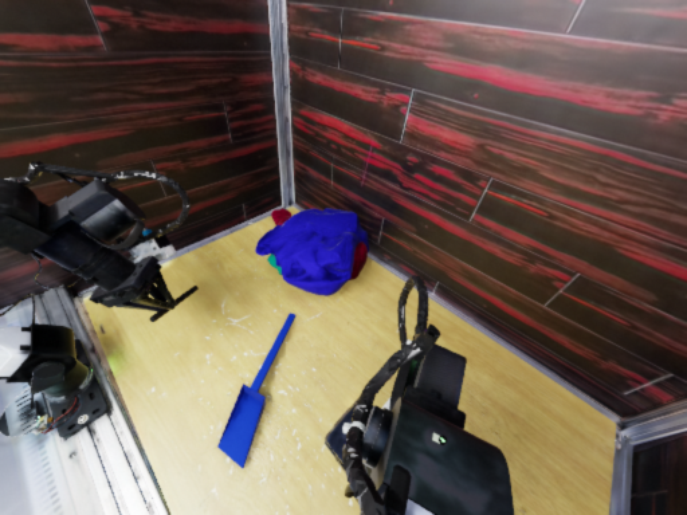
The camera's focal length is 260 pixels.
Between the blue cloth @ (320, 266) and the blue dustpan @ (235, 445), what's closest to the camera?
Answer:
the blue dustpan
pixel (62, 145) vs pixel (199, 444), which is further away
Answer:
pixel (62, 145)
What is the depth value of pixel (639, 48)?
Answer:
approximately 34.2 cm
How far away from the viewer does pixel (566, 212) sit?
Answer:
approximately 47.7 cm
Where along the depth axis is pixel (224, 353), counting from the camera?
Answer:
approximately 59.8 cm
How far is pixel (388, 14) from me, looking through this camera?
Answer:
approximately 52.3 cm
Estimate the distance from the camera to pixel (27, 333).
Answer:
approximately 42.1 cm
